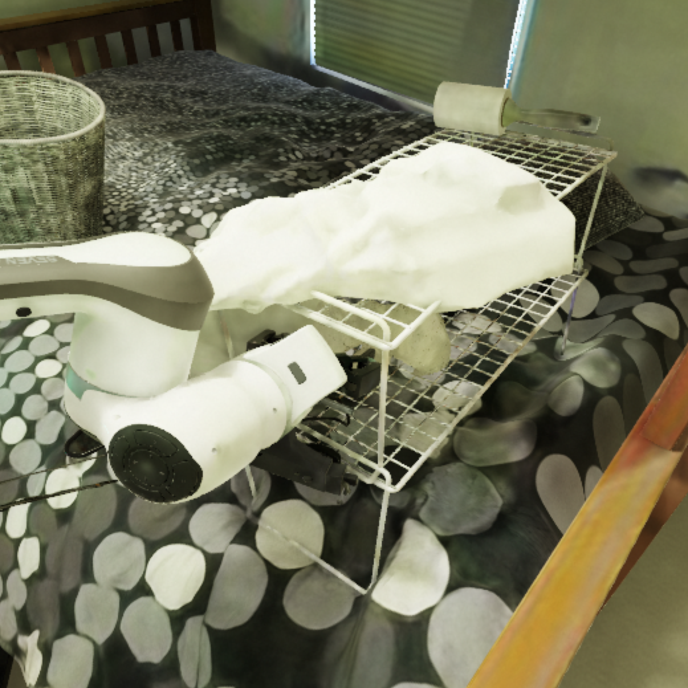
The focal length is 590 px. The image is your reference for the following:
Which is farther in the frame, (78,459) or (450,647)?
(78,459)

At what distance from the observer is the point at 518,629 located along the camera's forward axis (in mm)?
524

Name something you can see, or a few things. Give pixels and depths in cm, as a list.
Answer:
- white wire shelf rack [404, 479]: 61.5 cm
- lint roller [481, 109]: 86.4 cm
- woven basket [92, 169]: 115.0 cm

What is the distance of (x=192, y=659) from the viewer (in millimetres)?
703

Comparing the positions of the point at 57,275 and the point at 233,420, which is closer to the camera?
the point at 57,275

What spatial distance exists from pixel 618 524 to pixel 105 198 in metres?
1.29

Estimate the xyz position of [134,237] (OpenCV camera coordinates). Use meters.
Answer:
(-0.158, -0.079, 0.475)

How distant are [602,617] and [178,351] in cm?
143.2

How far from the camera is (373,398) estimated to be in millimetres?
926

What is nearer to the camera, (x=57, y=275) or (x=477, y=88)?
(x=57, y=275)

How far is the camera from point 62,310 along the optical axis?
43.3 cm

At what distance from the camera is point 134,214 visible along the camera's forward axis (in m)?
1.37

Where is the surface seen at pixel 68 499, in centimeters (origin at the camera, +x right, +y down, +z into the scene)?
(-38.4, 21.9, 84.5)

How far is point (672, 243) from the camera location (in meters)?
1.37

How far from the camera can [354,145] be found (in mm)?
1800

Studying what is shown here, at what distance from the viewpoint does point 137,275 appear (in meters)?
0.45

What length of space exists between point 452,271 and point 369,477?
0.23 m

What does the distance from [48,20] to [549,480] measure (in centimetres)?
198.4
